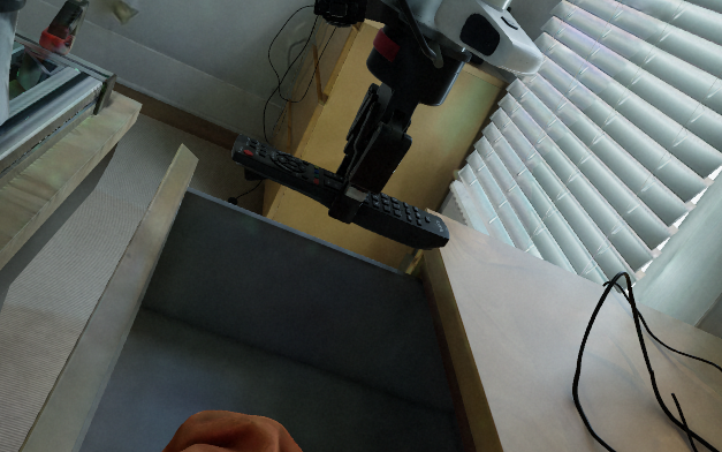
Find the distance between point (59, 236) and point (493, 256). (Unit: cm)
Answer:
132.3 cm
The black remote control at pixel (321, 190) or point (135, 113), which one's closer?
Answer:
the black remote control at pixel (321, 190)
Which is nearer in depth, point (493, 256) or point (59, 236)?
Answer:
point (493, 256)
